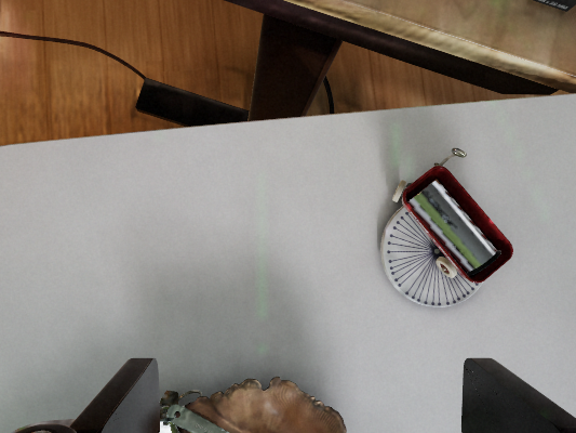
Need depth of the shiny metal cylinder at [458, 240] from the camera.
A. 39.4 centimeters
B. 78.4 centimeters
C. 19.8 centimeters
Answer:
A. 39.4 centimeters
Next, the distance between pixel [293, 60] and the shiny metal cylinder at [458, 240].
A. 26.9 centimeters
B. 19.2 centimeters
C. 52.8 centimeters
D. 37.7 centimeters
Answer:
D. 37.7 centimeters
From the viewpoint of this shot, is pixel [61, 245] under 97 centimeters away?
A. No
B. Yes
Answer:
B. Yes
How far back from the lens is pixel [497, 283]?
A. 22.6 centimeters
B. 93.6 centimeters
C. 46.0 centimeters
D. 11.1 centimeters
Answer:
C. 46.0 centimeters
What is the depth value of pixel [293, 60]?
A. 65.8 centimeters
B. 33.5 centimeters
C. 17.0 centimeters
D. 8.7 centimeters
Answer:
A. 65.8 centimeters
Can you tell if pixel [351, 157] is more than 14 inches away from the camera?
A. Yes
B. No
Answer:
A. Yes
